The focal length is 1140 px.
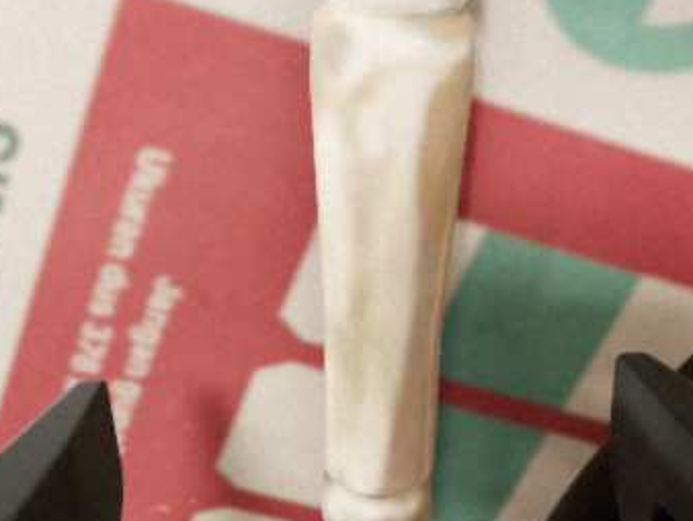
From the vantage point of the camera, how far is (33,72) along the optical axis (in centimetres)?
12.8

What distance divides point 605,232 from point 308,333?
4.0 centimetres

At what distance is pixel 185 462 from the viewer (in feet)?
0.532

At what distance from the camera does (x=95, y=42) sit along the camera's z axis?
0.126 metres

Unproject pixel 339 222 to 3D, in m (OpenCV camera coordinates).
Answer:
(-0.001, -0.004, 0.125)

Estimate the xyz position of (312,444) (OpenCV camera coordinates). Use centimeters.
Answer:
(-0.5, 2.5, 16.1)

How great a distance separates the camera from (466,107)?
11.9 cm

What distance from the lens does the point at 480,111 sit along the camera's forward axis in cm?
13.3

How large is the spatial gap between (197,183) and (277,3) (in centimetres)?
2.5

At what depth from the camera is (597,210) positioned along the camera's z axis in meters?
0.142

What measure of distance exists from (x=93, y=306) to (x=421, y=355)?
4.3 cm

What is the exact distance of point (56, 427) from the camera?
0.100 m

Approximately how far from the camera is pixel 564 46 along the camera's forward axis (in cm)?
12.9

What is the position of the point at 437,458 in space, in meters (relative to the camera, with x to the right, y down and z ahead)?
(0.013, 0.027, 0.164)

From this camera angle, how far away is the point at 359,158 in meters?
0.119
